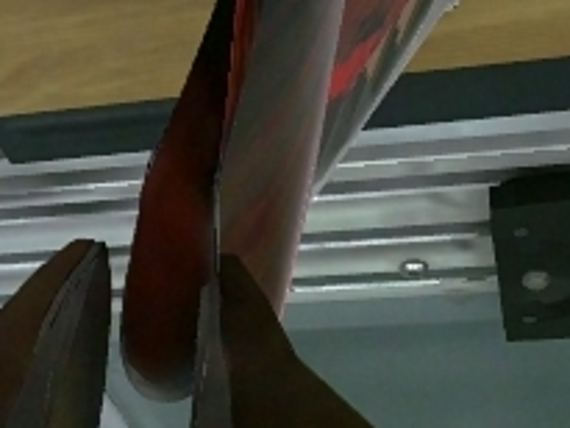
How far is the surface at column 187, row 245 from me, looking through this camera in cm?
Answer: Its depth is about 13.0cm.
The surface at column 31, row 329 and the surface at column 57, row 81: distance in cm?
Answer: My estimate is 23.9cm.
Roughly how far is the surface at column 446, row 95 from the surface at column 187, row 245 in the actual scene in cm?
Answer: Close to 21.8cm.
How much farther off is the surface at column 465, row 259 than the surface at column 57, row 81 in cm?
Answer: It's 5.5cm deeper.
